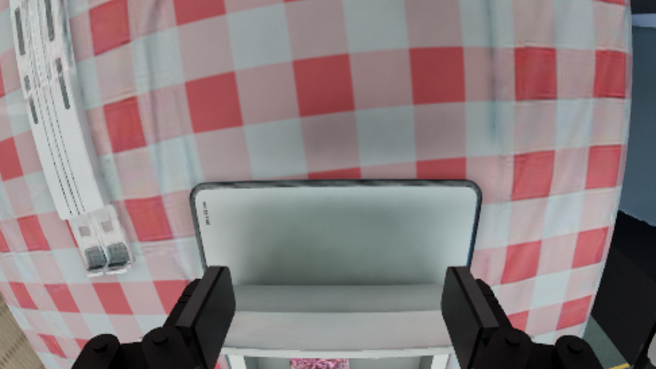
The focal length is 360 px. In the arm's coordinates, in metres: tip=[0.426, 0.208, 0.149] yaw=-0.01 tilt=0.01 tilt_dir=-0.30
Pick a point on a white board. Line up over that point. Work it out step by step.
White board: pixel (318, 230)
Going straight down, the gripper lands at: (338, 172)
Gap right in the image: about -0.016 m
Gap up in the image: about -0.046 m
Image right, in the arm's axes = (cos(yaw), sin(yaw)) = (cos(-0.01), sin(-0.01)) = (1.000, -0.010)
Image up, in the arm's axes = (-sin(yaw), cos(yaw)) = (0.010, 1.000)
Move = gap right * image right + gap up * image up = -0.016 * (1.000, -0.010) + (-0.046) * (0.010, 1.000) = (-0.016, -0.046) m
Target = tip + move = (0.426, 0.208) + (-0.016, -0.046) = (0.410, 0.162) m
Length of the move = sqrt((-0.016)^2 + (-0.046)^2) = 0.049 m
Lined up before the move (within 0.02 m)? 0.049 >= 0.02, so no
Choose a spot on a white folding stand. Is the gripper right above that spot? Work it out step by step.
White folding stand: pixel (41, 38)
Going straight down, the gripper lands at: (338, 172)
Gap right in the image: about -0.241 m
Gap up in the image: about 0.131 m
Image right, in the arm's axes = (cos(yaw), sin(yaw)) = (cos(-0.01), sin(-0.01)) = (1.000, -0.010)
Image up, in the arm's axes = (-sin(yaw), cos(yaw)) = (0.010, 1.000)
Move = gap right * image right + gap up * image up = -0.241 * (1.000, -0.010) + 0.131 * (0.010, 1.000) = (-0.240, 0.133) m
Target = tip + move = (0.426, 0.208) + (-0.240, 0.133) = (0.186, 0.341) m
Length of the move = sqrt((-0.240)^2 + 0.133^2) = 0.274 m
Lined up (within 0.02 m)? 0.274 >= 0.02, so no
